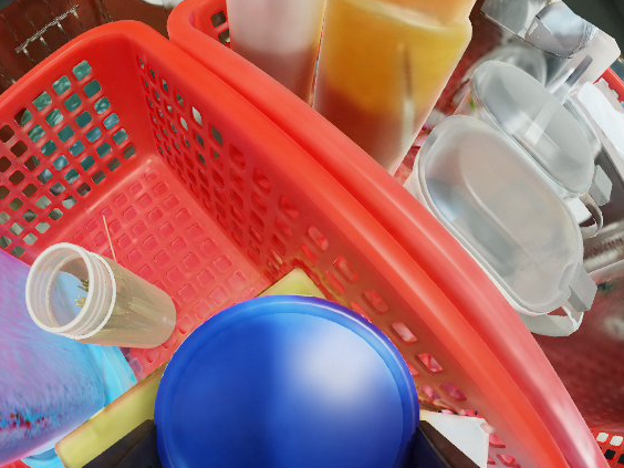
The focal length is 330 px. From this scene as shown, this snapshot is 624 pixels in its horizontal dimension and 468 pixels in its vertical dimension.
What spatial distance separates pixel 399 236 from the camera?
0.365ft

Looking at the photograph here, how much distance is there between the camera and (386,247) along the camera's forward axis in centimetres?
10.0

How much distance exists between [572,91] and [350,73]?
0.243 meters

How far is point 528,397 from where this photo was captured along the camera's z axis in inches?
3.93

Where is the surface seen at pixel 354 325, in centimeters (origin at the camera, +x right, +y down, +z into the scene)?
(1.3, 2.6, 9.2)

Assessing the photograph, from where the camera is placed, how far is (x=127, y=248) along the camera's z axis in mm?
200

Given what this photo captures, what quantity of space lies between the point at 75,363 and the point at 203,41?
18.2 centimetres

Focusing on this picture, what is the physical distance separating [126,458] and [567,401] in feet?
0.500

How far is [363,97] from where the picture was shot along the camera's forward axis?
0.144m

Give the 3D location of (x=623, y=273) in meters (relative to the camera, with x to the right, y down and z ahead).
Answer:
(0.190, 0.017, 0.133)

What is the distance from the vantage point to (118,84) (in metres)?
0.166

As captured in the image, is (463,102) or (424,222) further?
(463,102)

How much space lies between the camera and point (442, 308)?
0.310 feet

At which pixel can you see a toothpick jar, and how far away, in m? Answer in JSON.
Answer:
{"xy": [130, 301], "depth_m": 0.118}

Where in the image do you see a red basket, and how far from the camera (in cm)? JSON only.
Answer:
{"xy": [537, 458], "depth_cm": 7.9}

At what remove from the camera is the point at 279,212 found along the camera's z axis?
5.05 inches

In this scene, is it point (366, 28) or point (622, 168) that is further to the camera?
point (622, 168)

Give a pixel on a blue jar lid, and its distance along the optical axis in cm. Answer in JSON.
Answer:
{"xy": [283, 449], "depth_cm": 7.7}

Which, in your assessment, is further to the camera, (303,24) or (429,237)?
(303,24)

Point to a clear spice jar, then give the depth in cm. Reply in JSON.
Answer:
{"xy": [492, 95], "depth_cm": 15.1}

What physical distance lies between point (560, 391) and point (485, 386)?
0.141ft
